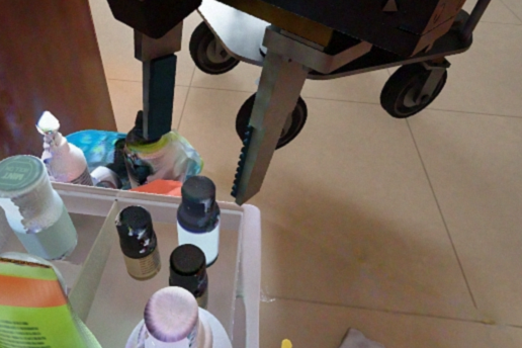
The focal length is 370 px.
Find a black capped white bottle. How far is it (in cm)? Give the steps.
Pixel: (203, 231)
Endpoints: (177, 221), (220, 221)
Size in pixels = 220 - 177 = 43 px
Physical size ~ 2.6 cm
Distance from the camera = focal length * physical size / size in pixels = 370 * 2.6 / 43 = 22.4 cm
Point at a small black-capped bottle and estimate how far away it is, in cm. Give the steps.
Pixel: (138, 229)
Endpoints: (120, 247), (156, 238)
Size in pixels = sqrt((156 - 120)**2 + (247 - 238)**2) = 37 px
Physical size ~ 2.3 cm
Distance from the camera = focal length * physical size / size in pixels = 370 * 2.3 / 37 = 23.0 cm
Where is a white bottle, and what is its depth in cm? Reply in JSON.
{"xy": [50, 226], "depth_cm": 23.0}
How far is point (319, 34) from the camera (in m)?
0.112
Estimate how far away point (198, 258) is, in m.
0.199
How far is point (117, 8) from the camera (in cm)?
12.0
